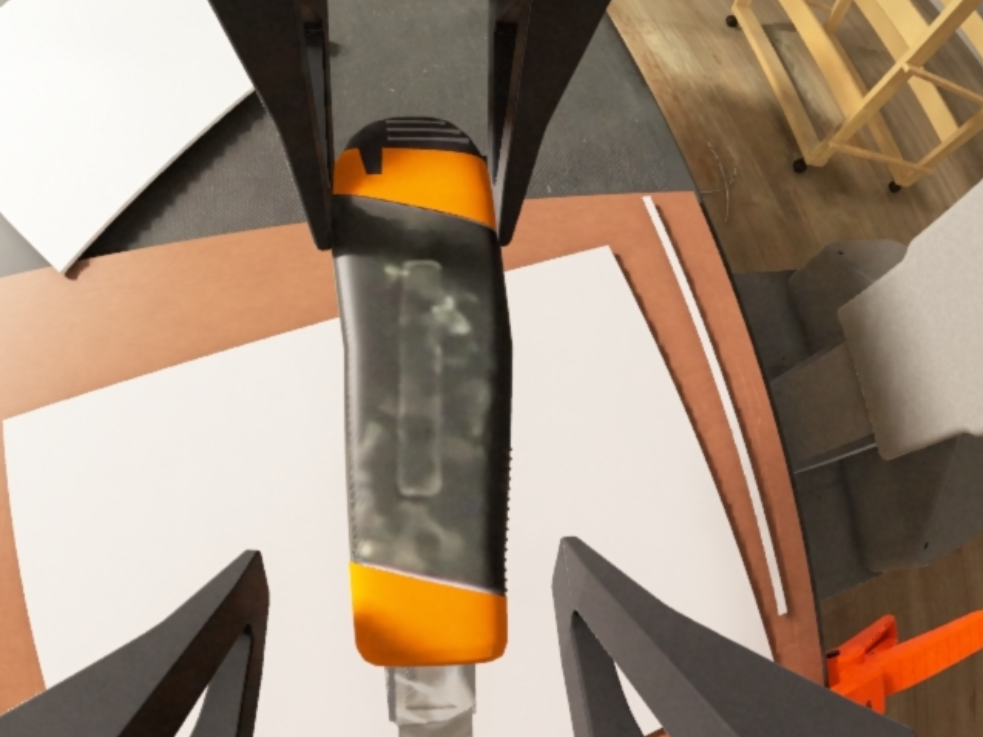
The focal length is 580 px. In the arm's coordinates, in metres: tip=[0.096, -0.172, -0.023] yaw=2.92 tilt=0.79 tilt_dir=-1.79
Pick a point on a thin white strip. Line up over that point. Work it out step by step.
Thin white strip: at (727, 406)
Going straight down, the gripper lands at: (410, 569)
Offset right in the picture ≈ 0.138 m
Offset up in the picture ≈ 0.061 m
Picture right, in the arm's axes = (cos(yaw), sin(yaw)) = (cos(2.92), sin(2.92)) = (-0.976, 0.220)
Picture up, in the arm's axes = (-sin(yaw), cos(yaw)) = (-0.220, -0.976)
Move = offset right × picture right + offset up × picture up = 0.138 × (-0.976, 0.220) + 0.061 × (-0.220, -0.976) = (-0.148, -0.029) m
Target = tip + move = (0.096, -0.172) + (-0.148, -0.029) = (-0.052, -0.201) m
Length of the move = √((-0.148)² + (-0.029)²) = 0.151 m
Lined up before moving (within 0.02 m)? 0.151 ≥ 0.02, so no
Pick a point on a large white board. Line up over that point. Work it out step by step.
Large white board: at (74, 39)
Going straight down, the gripper lands at: (410, 569)
Offset right in the picture ≈ -0.233 m
Offset up in the picture ≈ 0.315 m
Picture right, in the arm's axes = (cos(yaw), sin(yaw)) = (cos(2.92), sin(2.92)) = (-0.976, 0.220)
Picture up, in the arm's axes = (-sin(yaw), cos(yaw)) = (-0.220, -0.976)
Move = offset right × picture right + offset up × picture up = -0.233 × (-0.976, 0.220) + 0.315 × (-0.220, -0.976) = (0.158, -0.359) m
Target = tip + move = (0.096, -0.172) + (0.158, -0.359) = (0.254, -0.531) m
Length of the move = √(0.158² + (-0.359)²) = 0.392 m
Lined up before moving (within 0.02 m)? 0.392 ≥ 0.02, so no
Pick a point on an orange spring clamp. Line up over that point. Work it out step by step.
Orange spring clamp: at (908, 662)
Going straight down, the gripper lands at: (410, 569)
Offset right in the picture ≈ 0.227 m
Offset up in the picture ≈ -0.071 m
Picture right, in the arm's axes = (cos(yaw), sin(yaw)) = (cos(2.92), sin(2.92)) = (-0.976, 0.220)
Picture up, in the arm's axes = (-sin(yaw), cos(yaw)) = (-0.220, -0.976)
Move = offset right × picture right + offset up × picture up = 0.227 × (-0.976, 0.220) + (-0.071) × (-0.220, -0.976) = (-0.206, 0.119) m
Target = tip + move = (0.096, -0.172) + (-0.206, 0.119) = (-0.110, -0.053) m
Length of the move = √((-0.206)² + 0.119²) = 0.238 m
Lined up before moving (within 0.02 m)? 0.238 ≥ 0.02, so no
